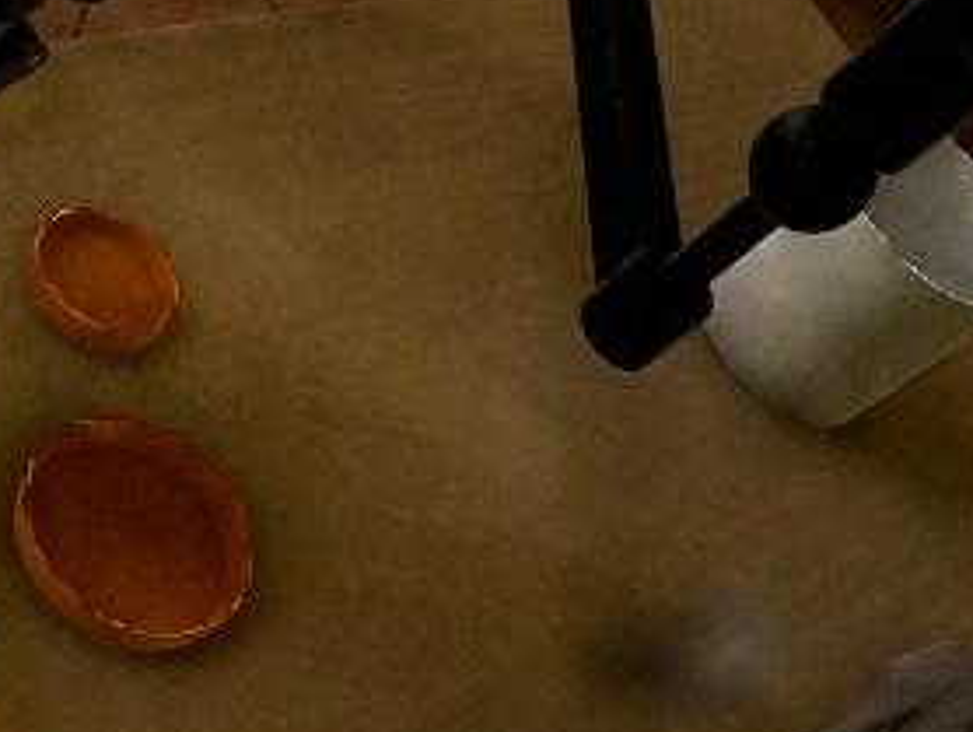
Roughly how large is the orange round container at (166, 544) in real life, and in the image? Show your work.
Actual size ≈ 8.8 cm
Edge pixels: (42, 443), (221, 622)
Size in the image = √((221 − 42)² + (622 − 443)²) = 253 px
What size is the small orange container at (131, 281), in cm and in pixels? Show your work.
Actual size ≈ 5.9 cm
Edge pixels: (45, 222), (157, 334)
Size in the image = √((157 − 45)² + (334 − 222)²) = 158 px
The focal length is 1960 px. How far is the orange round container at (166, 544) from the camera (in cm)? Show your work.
Depth = focal length × actual size ÷ size in the image = 1960 × 8.8 ÷ 253 = 68.2 cm
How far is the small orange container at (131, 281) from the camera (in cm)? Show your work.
Depth = focal length × actual size ÷ size in the image = 1960 × 5.9 ÷ 158 = 73.2 cm
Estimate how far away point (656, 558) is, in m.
0.844
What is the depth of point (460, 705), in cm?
73.6
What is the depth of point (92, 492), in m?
0.691
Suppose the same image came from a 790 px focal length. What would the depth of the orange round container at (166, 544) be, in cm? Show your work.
Depth = focal length × actual size ÷ size in the image = 790 × 8.8 ÷ 253 = 27.5 cm
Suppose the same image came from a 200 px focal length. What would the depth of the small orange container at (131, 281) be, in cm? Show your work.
Depth = focal length × actual size ÷ size in the image = 200 × 5.9 ÷ 158 = 7.5 cm
